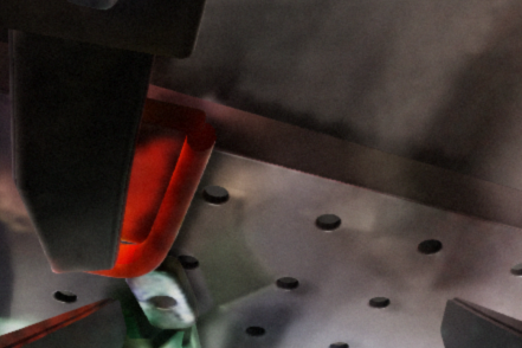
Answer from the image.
[INFO] wrist-cam vertical offset from the tool axis to the spot at (425, 247): 1.0 cm up
[INFO] the spot at (479, 81) left-right relation to gripper: right
[INFO] the spot at (412, 82) above/below tool axis (wrist cam): 5.1 cm up
[INFO] gripper advance to level with the spot at (412, 82): 1.6 cm
[INFO] the spot at (412, 82) left-right relation to gripper: right
[INFO] remaining end effector advance to the spot at (479, 81): 1.6 cm
[INFO] jaw tips to the spot at (425, 247) forward along the tool axis: 1.0 cm
